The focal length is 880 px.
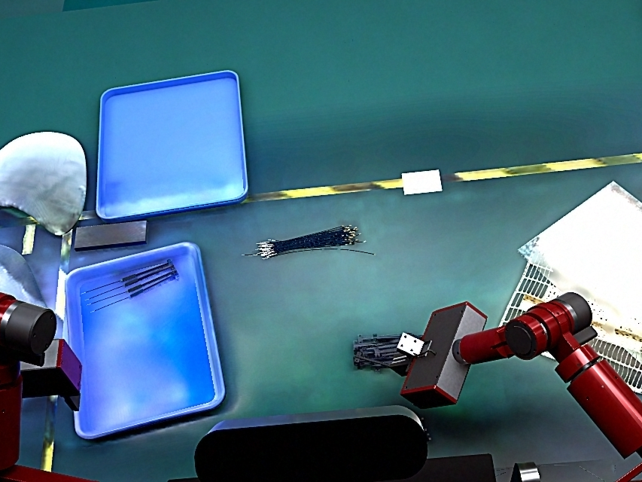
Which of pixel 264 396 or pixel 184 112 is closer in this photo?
pixel 264 396

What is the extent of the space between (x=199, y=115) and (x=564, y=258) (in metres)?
0.781

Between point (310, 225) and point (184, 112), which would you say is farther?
point (184, 112)

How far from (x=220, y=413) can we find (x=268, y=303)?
214mm

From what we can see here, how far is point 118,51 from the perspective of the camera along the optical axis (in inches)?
76.07

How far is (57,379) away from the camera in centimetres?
118.0

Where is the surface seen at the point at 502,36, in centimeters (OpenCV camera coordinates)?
(38.0, -42.8, 184.1)

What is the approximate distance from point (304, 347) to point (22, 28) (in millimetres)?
1080

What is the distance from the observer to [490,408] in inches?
54.42

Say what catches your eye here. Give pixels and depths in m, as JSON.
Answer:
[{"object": "blue tray", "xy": [163, 132], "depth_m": 1.779}, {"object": "flat rectangular slab", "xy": [109, 239], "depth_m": 1.625}]

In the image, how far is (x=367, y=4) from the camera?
6.360ft

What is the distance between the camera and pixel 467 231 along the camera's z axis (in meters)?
1.574

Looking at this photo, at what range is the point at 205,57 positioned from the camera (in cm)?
189.4

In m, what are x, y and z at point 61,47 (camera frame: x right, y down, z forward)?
(-0.584, -0.434, 1.958)

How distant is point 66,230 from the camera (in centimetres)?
165.1

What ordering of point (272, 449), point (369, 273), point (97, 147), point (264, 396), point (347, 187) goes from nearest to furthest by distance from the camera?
point (272, 449), point (264, 396), point (369, 273), point (347, 187), point (97, 147)

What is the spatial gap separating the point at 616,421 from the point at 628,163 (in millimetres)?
672

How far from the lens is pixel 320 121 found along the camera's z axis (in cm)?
175.7
